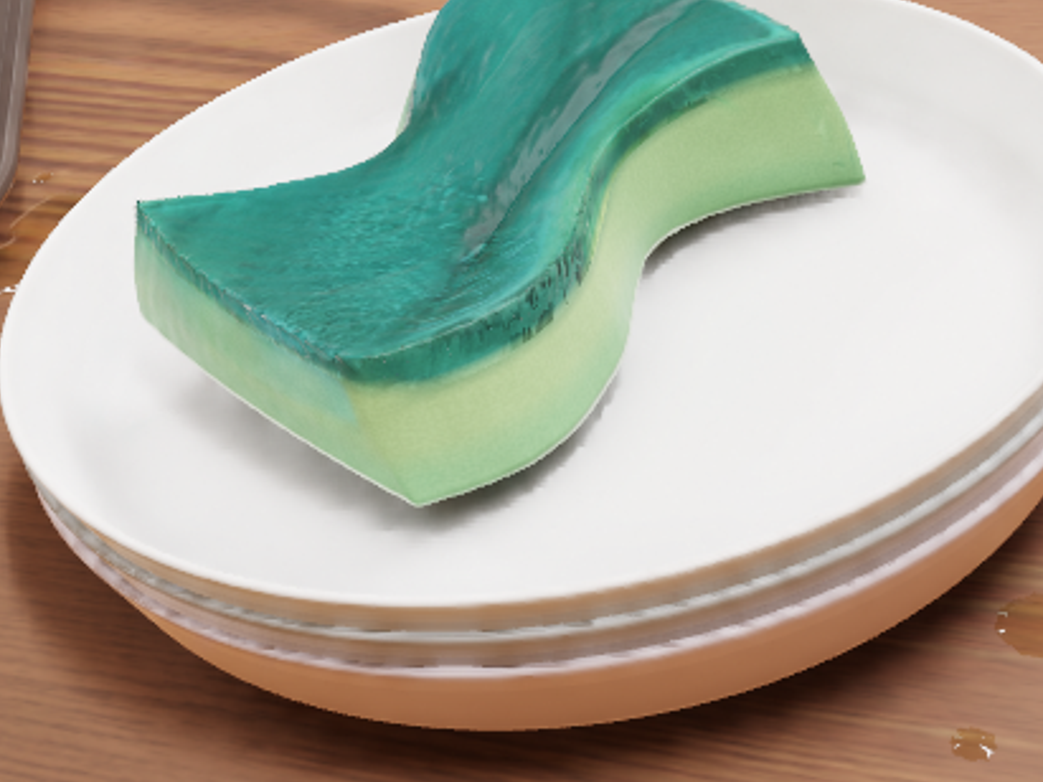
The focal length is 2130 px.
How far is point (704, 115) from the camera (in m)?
0.363
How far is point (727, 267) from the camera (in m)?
0.364
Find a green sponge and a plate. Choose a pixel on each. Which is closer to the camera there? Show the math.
Green sponge: at (574, 148), depth ≈ 34.9 cm
Plate: at (721, 676), depth ≈ 28.6 cm
Depths: 28.6 < 34.9
Closer to the camera: plate
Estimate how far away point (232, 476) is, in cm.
34.2
